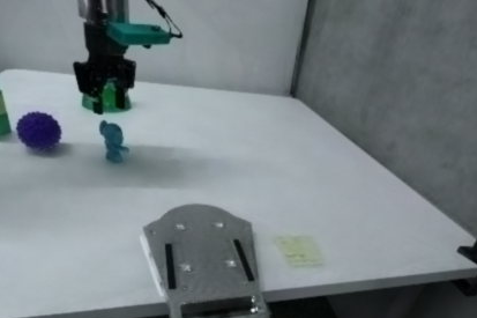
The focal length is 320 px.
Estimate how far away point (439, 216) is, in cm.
78.8
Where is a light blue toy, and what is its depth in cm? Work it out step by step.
Location: (114, 134)
Edges: (110, 122), (119, 162)
Size in pixels = √((119 − 110)² + (162 − 122)²) = 41 px
Physical size ≈ 9.2 cm
Depth = focal length × physical size / size in pixels = 320 × 9.2 / 41 = 71.8 cm
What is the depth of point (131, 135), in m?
0.891
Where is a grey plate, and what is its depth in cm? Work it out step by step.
Location: (180, 252)
Edges: (159, 286), (257, 265)
Size in pixels = √((257 − 159)² + (286 − 265)²) = 100 px
Physical size ≈ 14.9 cm
Depth = focal length × physical size / size in pixels = 320 × 14.9 / 100 = 47.7 cm
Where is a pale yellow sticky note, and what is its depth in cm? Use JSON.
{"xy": [302, 253], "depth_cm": 57.4}
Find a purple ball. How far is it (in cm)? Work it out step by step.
Location: (38, 127)
Edges: (36, 112), (41, 150)
Size in pixels = √((41 − 36)² + (150 − 112)²) = 38 px
Physical size ≈ 8.2 cm
Depth = focal length × physical size / size in pixels = 320 × 8.2 / 38 = 69.1 cm
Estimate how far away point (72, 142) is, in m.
0.796
